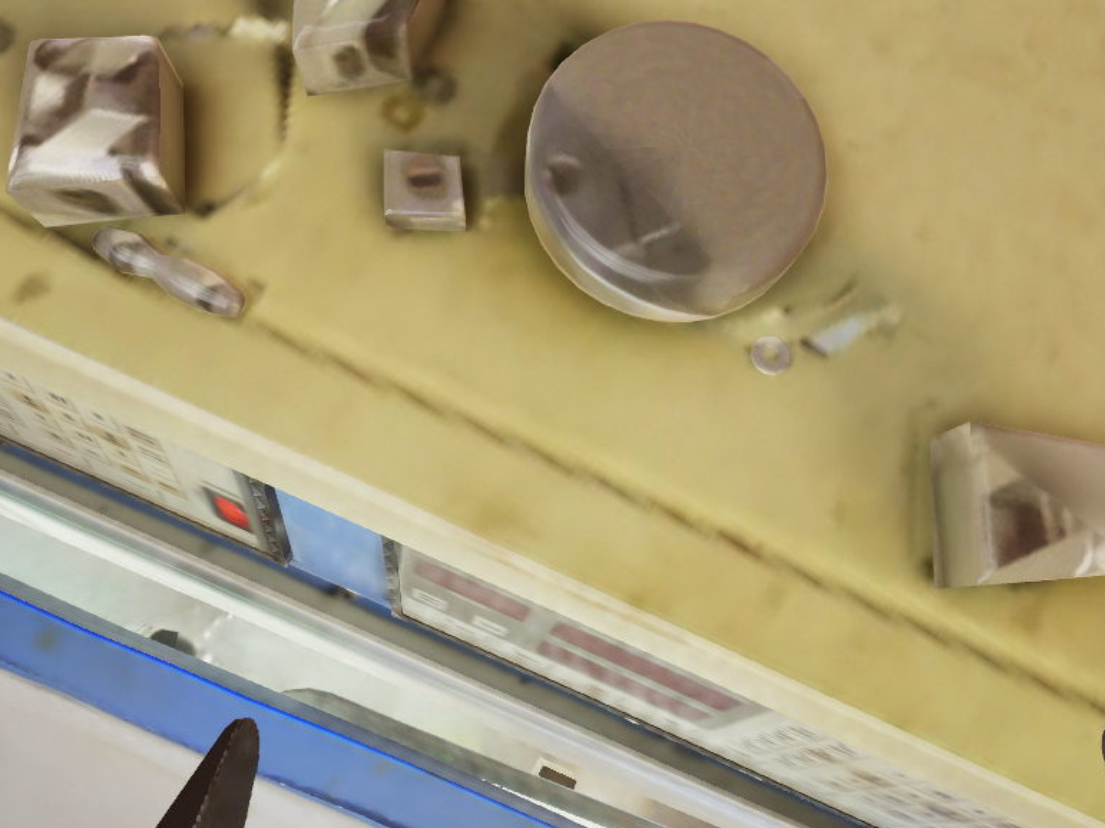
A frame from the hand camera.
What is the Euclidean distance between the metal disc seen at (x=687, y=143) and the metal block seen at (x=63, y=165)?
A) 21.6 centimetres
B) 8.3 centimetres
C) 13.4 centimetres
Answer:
C)
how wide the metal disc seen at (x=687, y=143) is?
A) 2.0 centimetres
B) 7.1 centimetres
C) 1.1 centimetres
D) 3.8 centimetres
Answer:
B)
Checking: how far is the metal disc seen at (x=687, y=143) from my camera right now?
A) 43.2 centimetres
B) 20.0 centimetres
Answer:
B)
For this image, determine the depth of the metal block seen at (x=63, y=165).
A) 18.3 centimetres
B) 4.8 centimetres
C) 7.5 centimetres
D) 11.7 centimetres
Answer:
A)
